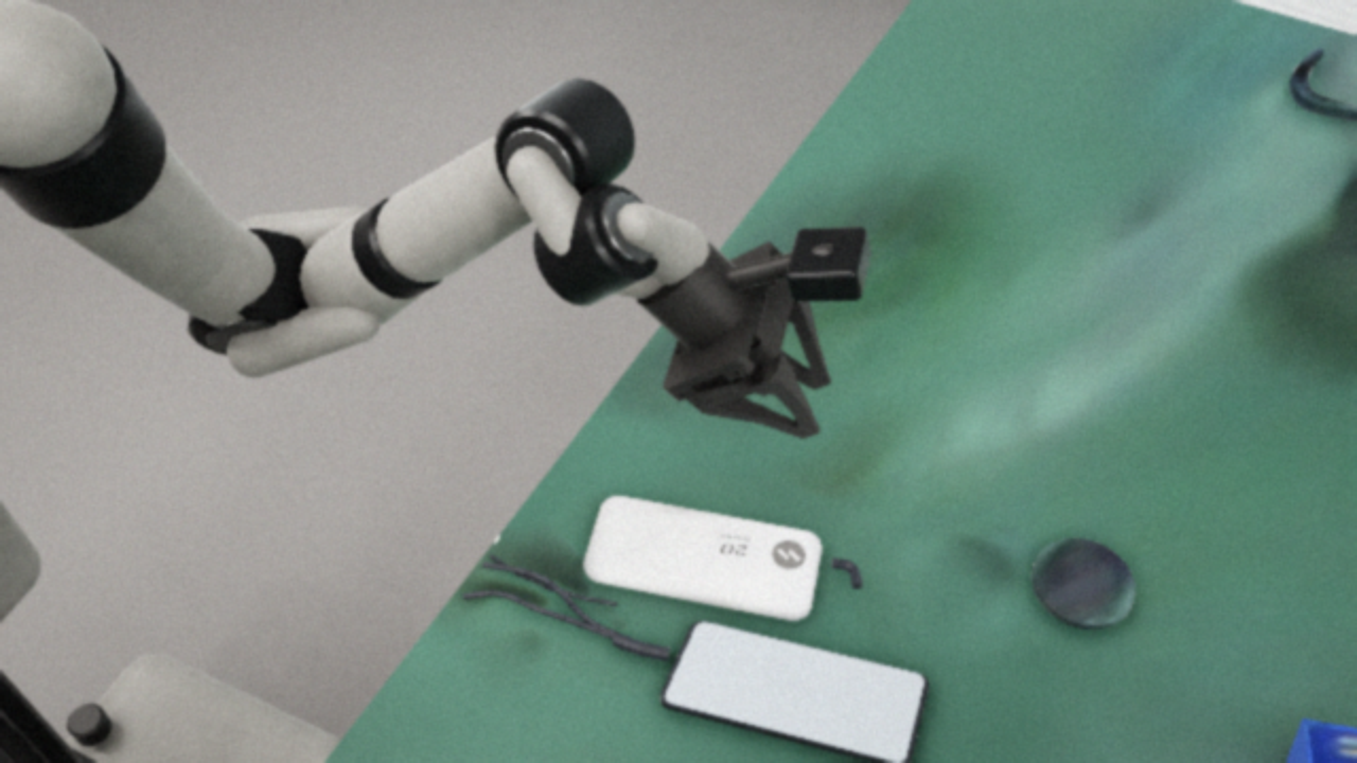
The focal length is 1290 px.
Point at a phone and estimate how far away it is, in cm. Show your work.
Location: (874, 700)
Edge pixels: (674, 662), (920, 724)
Apparent size = sqrt((920 - 674)^2 + (724 - 662)^2) = 254 px
Physical size: about 16.5 cm
Distance from the camera = focal length * physical size / apparent size = 1290 * 16.5 / 254 = 83.8 cm
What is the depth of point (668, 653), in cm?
87.2
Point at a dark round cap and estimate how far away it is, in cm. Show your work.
Location: (1073, 583)
Edge pixels: (1033, 583), (1134, 583)
Apparent size = 1134 - 1033 = 101 px
Physical size: about 7.1 cm
Distance from the camera = focal length * physical size / apparent size = 1290 * 7.1 / 101 = 90.7 cm
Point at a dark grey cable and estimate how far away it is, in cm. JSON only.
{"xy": [630, 647], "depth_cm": 87.0}
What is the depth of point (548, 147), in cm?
70.6
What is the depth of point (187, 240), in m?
0.77
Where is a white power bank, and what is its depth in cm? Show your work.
Location: (651, 535)
Edge pixels: (592, 535), (815, 578)
Apparent size = sqrt((815 - 592)^2 + (578 - 535)^2) = 227 px
Physical size: about 16.1 cm
Distance from the camera = focal length * physical size / apparent size = 1290 * 16.1 / 227 = 91.5 cm
